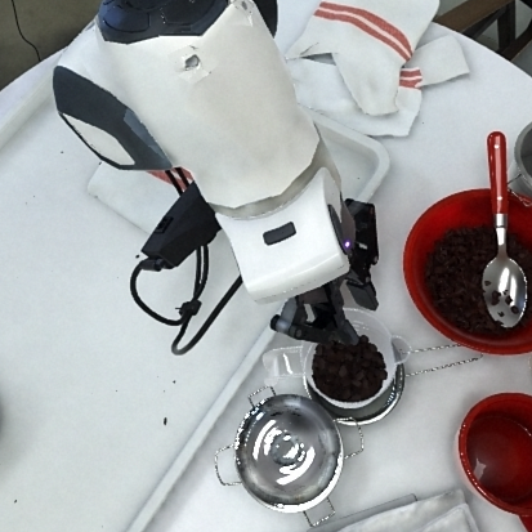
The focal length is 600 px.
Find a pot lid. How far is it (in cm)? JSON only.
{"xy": [294, 427], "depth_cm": 53.5}
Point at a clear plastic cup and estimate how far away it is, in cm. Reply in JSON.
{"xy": [295, 358], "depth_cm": 53.6}
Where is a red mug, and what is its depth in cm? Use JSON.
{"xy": [517, 450], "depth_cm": 54.4}
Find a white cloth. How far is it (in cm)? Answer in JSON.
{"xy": [352, 18], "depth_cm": 76.4}
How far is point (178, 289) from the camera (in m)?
0.659
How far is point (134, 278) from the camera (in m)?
0.504
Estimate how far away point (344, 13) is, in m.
0.769
